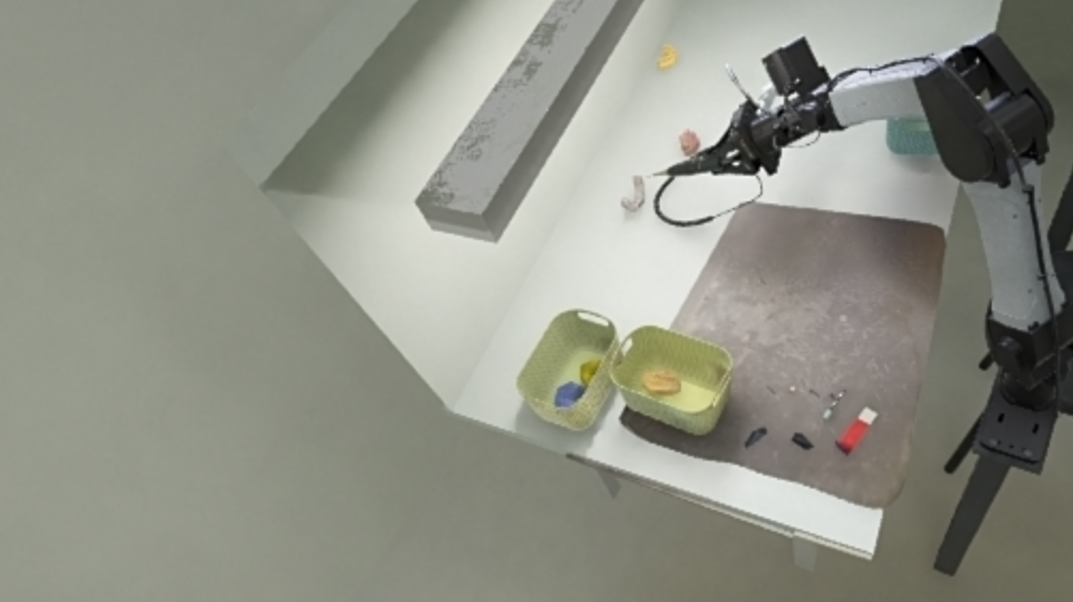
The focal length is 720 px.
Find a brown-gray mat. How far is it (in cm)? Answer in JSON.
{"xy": [763, 273], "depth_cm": 116.8}
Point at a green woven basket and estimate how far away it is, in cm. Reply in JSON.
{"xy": [538, 384], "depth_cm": 110.4}
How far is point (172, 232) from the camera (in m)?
1.168
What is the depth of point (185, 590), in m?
1.388
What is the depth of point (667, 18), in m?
1.598
